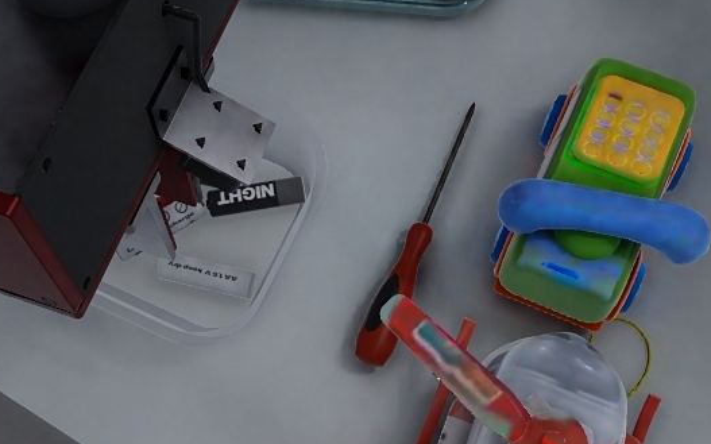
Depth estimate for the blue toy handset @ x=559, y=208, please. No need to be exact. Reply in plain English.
It's roughly 15 inches from the lens.
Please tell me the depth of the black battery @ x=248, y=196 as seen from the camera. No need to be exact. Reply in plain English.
Roughly 18 inches from the viewpoint.
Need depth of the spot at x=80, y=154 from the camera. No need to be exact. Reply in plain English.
That's 11 inches.
